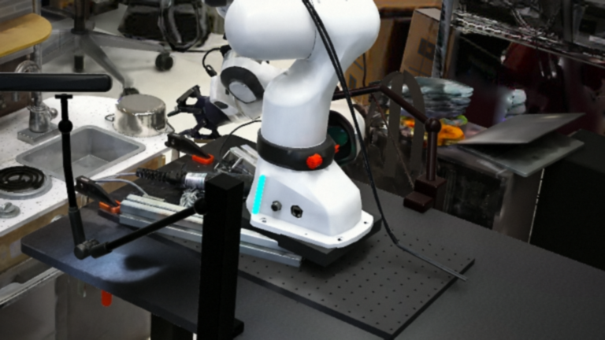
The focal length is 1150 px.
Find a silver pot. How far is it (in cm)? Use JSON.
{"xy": [128, 115], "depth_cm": 264.4}
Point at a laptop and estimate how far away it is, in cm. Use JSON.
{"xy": [536, 142], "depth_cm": 312.5}
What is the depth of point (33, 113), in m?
2.580
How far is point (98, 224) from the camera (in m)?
2.011
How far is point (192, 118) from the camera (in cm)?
415.4
